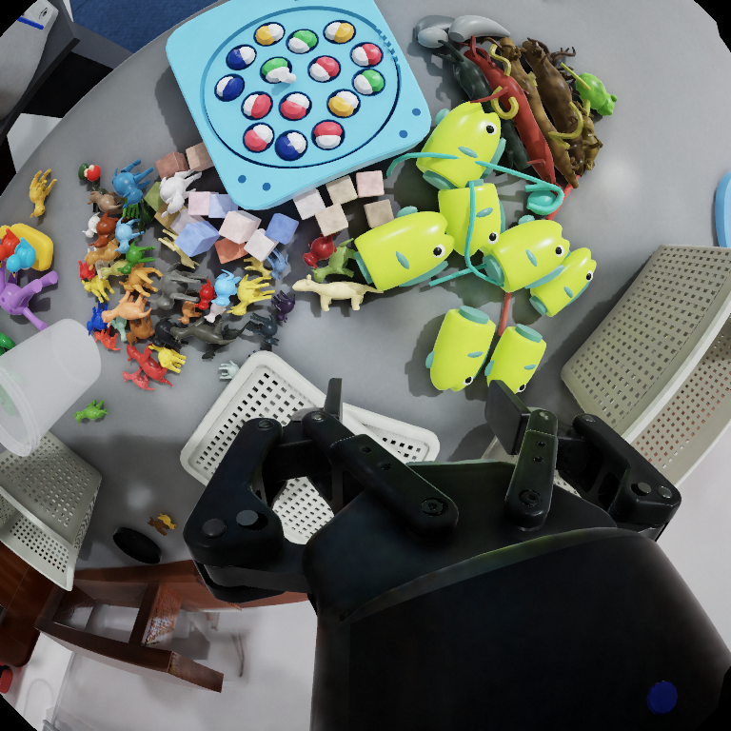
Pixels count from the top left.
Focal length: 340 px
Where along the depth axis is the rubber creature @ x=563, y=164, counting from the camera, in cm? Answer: Somewhere near 22.2 centimetres.
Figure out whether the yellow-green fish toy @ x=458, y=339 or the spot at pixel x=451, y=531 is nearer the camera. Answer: The spot at pixel x=451, y=531, it seems.
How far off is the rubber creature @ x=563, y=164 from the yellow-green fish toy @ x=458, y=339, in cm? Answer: Best guess: 18.7 centimetres.
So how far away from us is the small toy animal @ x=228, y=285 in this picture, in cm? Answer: It's 25.0 centimetres away.
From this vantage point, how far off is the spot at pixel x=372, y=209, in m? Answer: The spot at pixel x=372, y=209 sits about 0.236 metres away.
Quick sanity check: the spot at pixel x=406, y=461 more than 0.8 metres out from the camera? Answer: No
